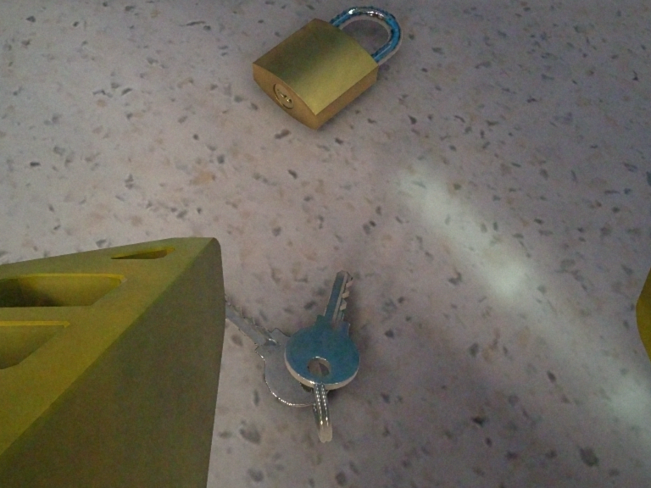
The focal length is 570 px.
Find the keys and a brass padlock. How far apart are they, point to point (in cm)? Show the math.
Keys: pixel (323, 342), depth ≈ 11.6 cm
Brass padlock: pixel (312, 77), depth ≈ 14.6 cm
Gap in the image plane ≈ 6.3 cm
Depth gap = 14.6 - 11.6 = 3.0 cm
Total distance = sqrt(gap in the image plane^2 + depth gap^2) = sqrt(6.3^2 + 3.0^2) = 7.0 cm
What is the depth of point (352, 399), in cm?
12.3
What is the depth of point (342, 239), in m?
0.139
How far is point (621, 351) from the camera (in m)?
0.128
